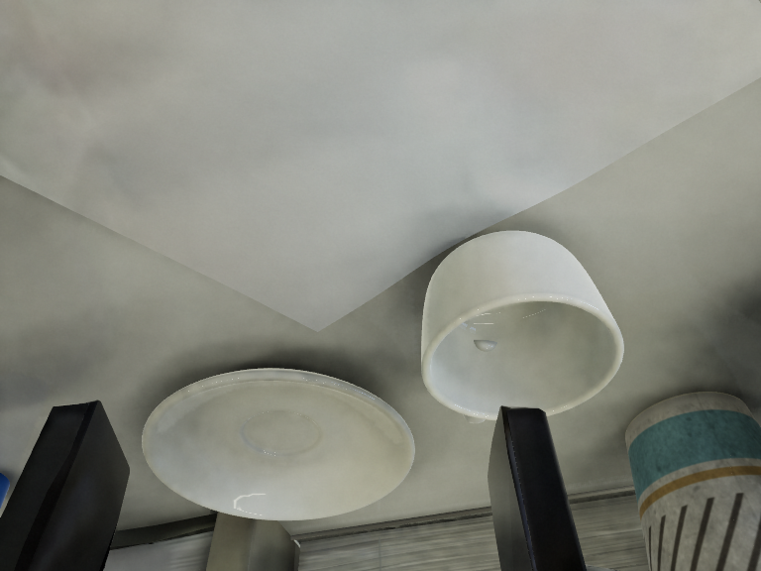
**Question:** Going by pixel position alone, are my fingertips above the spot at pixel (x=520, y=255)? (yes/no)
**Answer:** No

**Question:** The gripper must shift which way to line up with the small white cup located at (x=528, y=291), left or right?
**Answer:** Right

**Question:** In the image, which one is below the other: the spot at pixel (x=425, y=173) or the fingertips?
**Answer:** The fingertips

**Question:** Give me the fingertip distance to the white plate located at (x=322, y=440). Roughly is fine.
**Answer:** 0.20 meters

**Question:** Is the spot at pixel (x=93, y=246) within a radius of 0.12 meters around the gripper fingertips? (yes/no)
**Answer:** No

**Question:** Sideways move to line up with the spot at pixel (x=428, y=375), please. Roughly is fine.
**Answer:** Right: 0.03 meters

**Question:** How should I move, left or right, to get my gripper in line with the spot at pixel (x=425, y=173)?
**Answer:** Right

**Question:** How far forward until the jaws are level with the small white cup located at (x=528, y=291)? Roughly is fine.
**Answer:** 0.07 meters

